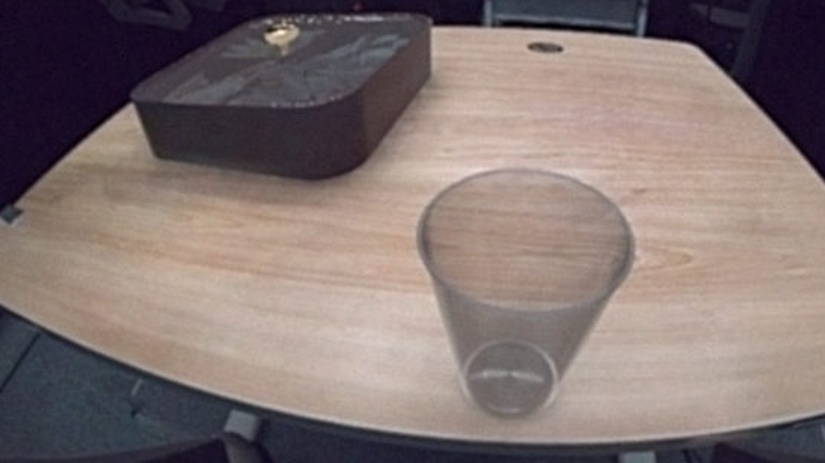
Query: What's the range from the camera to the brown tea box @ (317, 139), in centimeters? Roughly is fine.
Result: 31 centimeters.
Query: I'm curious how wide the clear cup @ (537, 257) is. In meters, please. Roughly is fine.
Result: 0.07 meters.
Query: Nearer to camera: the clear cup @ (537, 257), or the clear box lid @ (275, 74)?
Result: The clear cup.
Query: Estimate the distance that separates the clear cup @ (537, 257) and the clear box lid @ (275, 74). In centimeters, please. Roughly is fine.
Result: 29 centimeters.
